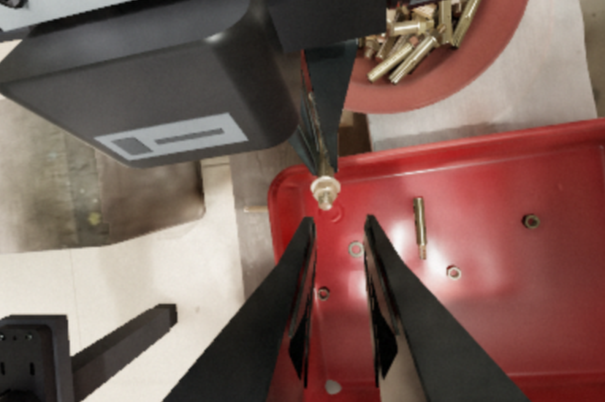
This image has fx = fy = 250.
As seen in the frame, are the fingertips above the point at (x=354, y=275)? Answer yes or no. Yes.
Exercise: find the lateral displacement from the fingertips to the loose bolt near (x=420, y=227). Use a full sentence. The horizontal offset in the image from the tool tip to the loose bolt near (x=420, y=227) is 77 mm to the right.
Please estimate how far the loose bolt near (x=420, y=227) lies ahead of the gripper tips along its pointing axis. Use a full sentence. The remaining forward travel before the fingers are even with the loose bolt near (x=420, y=227) is 75 mm.
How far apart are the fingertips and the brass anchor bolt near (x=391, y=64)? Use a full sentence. From the end effector fingertips to the brass anchor bolt near (x=391, y=64) it is 174 mm.
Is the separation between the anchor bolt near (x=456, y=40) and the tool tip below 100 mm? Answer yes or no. no
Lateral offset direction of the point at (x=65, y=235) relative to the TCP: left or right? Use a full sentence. Horizontally, the point at (x=65, y=235) is offset from the gripper to the left.
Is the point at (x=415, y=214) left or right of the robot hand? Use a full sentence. To reach the point at (x=415, y=214), the hand has to go right.
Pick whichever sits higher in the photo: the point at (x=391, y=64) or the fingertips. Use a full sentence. In the photo, the point at (x=391, y=64) appears higher than the fingertips.
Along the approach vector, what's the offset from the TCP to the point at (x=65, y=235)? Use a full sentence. Looking down the gripper's axis, the fingertips are behind the point at (x=65, y=235) by 109 mm.
